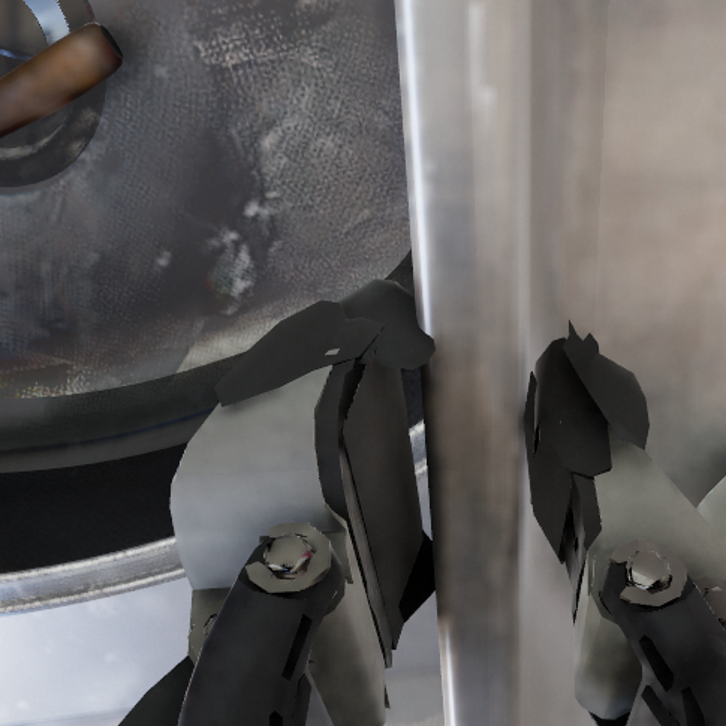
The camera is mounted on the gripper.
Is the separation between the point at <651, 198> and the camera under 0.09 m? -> No
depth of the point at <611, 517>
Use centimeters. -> 9.3 cm
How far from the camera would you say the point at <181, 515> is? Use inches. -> 3.4 in
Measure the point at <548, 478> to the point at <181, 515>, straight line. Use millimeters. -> 52 mm
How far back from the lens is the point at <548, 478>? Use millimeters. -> 106 mm
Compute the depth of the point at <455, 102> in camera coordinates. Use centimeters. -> 8.5 cm
